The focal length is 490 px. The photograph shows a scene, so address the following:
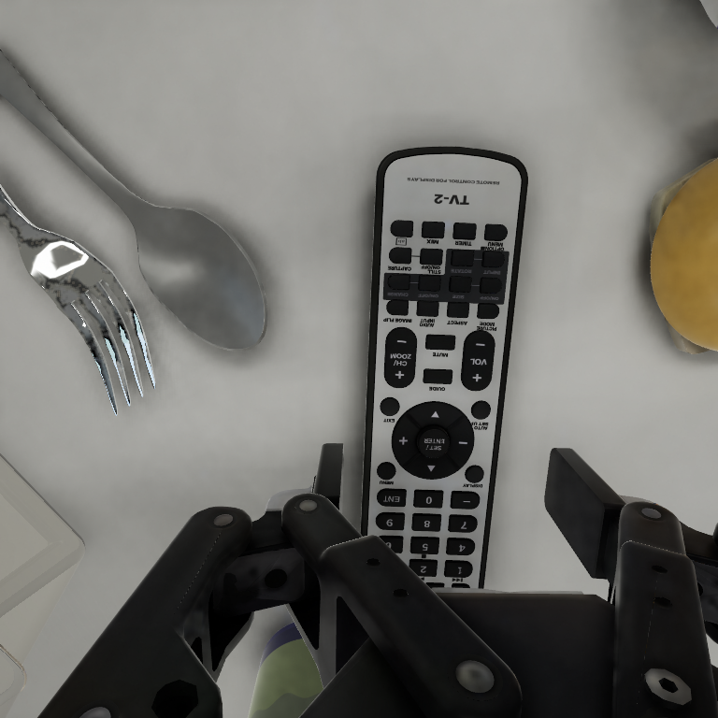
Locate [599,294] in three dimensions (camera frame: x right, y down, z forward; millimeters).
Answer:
(93, -25, 191)

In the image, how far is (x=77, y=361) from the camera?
19.6cm

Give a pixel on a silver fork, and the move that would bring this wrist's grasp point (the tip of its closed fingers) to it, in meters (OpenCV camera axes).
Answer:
[50, 262], offset (-0.140, -0.070, 0.013)

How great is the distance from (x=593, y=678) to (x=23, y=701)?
27.5 cm

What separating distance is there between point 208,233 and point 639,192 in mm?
160

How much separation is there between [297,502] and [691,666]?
0.077 meters

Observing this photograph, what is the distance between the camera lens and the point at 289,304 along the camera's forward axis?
0.627 feet

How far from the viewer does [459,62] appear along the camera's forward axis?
17.3cm

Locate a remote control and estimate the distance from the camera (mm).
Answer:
[433, 460], 182 mm

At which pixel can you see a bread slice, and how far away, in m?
[667,196], 0.175 m

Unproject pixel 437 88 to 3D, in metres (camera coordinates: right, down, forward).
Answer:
(0.028, -0.096, 0.174)

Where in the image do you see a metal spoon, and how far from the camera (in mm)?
(210, 303), 182 mm

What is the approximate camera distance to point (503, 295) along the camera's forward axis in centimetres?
16.9

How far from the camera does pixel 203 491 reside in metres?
0.209

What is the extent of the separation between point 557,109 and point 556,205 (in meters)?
0.033

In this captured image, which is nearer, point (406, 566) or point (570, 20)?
point (406, 566)

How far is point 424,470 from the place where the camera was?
7.17 inches

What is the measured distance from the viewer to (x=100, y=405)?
0.655ft

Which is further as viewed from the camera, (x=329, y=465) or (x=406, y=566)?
(x=329, y=465)

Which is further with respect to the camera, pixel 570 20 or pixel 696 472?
pixel 696 472

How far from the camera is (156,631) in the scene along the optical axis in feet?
0.252
